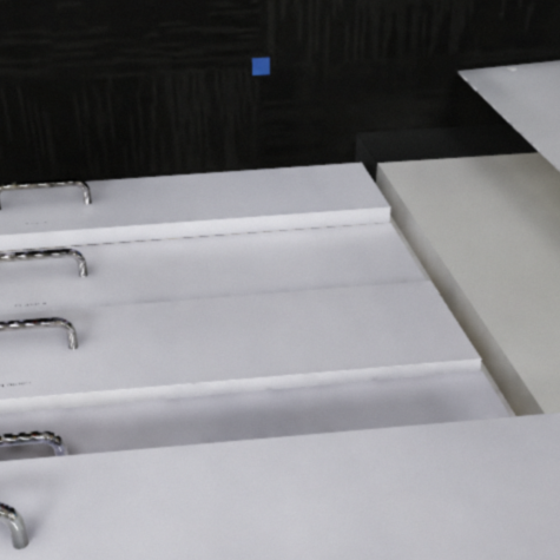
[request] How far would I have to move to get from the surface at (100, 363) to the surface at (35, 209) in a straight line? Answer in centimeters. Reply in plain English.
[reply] Between the surface at (100, 363) and the surface at (35, 209), the distance is 31.6 cm.
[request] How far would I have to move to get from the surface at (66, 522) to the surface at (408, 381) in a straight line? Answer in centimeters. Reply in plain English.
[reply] Between the surface at (66, 522) and the surface at (408, 381), the distance is 32.2 cm.
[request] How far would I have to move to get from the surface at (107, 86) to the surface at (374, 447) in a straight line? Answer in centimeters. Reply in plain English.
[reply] Between the surface at (107, 86) and the surface at (374, 447), the distance is 73.6 cm.
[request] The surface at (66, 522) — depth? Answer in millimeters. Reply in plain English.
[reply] The distance between the lens and the surface at (66, 522) is 431 mm.
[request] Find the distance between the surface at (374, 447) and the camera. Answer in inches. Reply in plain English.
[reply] From the lens, the surface at (374, 447) is about 19.2 in away.
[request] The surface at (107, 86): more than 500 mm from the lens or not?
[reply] yes
